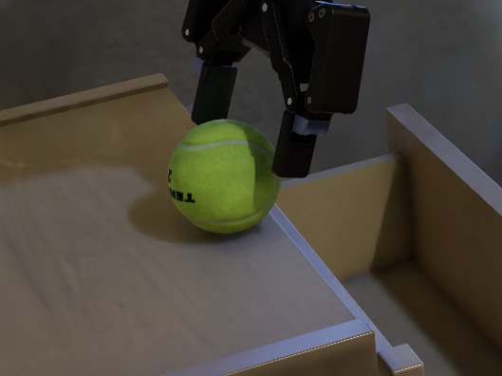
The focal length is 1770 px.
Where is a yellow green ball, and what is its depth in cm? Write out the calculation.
Pixel: (234, 165)
Opposite edges: (210, 120), (236, 231)
Size in the image = sqrt((236 - 210)^2 + (231 - 120)^2) = 114 px
Actual size ≈ 6.6 cm
Distance = focal length * actual size / size in the image = 1770 * 6.6 / 114 = 102.5 cm
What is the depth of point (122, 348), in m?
0.945
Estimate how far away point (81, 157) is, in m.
1.161
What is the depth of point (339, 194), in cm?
130.6
